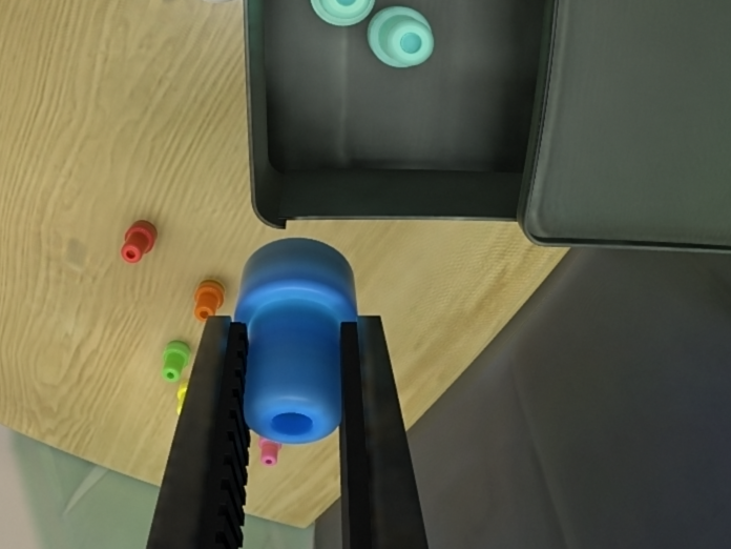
Query: Estimate how far from the lens the red stepped cylinder at (145,230) is.
A. 0.395 metres
B. 0.051 metres
C. 0.101 metres
D. 0.200 metres
Result: A
Query: Which is farther from the spot the photo was taken from, the orange stepped cylinder at (204,293) or the blue stepped cylinder at (293,285)?
A. the blue stepped cylinder
B. the orange stepped cylinder
Result: B
Query: How much distance separates the camera from the surface at (373,33)?
A. 0.197 metres
B. 0.369 metres
Result: A
Query: Is the green stepped cylinder at (172,363) at a shallower depth than the surface at (504,38)?
A. No
B. Yes
Result: A
Query: Say how far the blue stepped cylinder at (293,285) is from the orange stepped cylinder at (204,293).
A. 0.351 metres
B. 0.553 metres
Result: A
Query: Tell me if the surface at (554,18) is nearer to the camera than 0.3 metres.
A. No
B. Yes
Result: B
Query: Distance of the surface at (372,12) from the lens?
A. 0.123 metres
B. 0.207 metres
C. 0.074 metres
D. 0.346 metres
Result: B
Query: Need to know if the surface at (459,84) is further from the camera than the surface at (193,439).
A. Yes
B. No
Result: A
